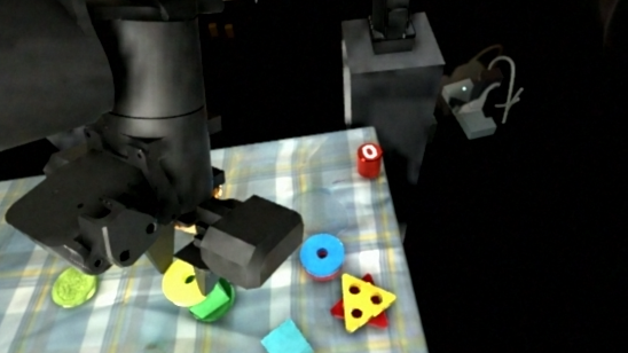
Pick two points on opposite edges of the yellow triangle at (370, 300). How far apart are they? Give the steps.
Physical span ~ 4.6 cm
Edge pixels: (345, 303), (395, 299)
Span in pixels = sqrt((395 - 345)**2 + (303 - 299)**2) = 50 px
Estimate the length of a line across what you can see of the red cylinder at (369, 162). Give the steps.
Physical span ~ 4.0 cm
Edge pixels: (369, 143), (369, 178)
Span in pixels = 178 - 143 = 35 px
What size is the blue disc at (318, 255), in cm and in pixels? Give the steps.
Physical span ~ 4.4 cm
Edge pixels: (300, 255), (344, 255)
Span in pixels = 344 - 300 = 44 px
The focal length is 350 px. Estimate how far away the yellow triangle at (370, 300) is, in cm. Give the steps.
Depth = focal length * physical span / span in pixels = 350 * 4.6 / 50 = 32.2 cm
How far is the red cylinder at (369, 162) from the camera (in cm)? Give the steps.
Depth = focal length * physical span / span in pixels = 350 * 4.0 / 35 = 40.0 cm
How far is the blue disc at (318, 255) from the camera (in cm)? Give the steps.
Depth = focal length * physical span / span in pixels = 350 * 4.4 / 44 = 35.0 cm
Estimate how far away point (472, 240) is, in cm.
118.5
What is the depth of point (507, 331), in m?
1.025
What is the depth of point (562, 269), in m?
1.111
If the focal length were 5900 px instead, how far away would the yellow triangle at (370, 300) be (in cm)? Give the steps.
Depth = focal length * physical span / span in pixels = 5900 * 4.6 / 50 = 542.8 cm
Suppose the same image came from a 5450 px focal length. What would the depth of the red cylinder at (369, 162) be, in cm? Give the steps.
Depth = focal length * physical span / span in pixels = 5450 * 4.0 / 35 = 622.9 cm
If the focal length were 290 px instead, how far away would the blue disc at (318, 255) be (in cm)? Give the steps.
Depth = focal length * physical span / span in pixels = 290 * 4.4 / 44 = 29.0 cm
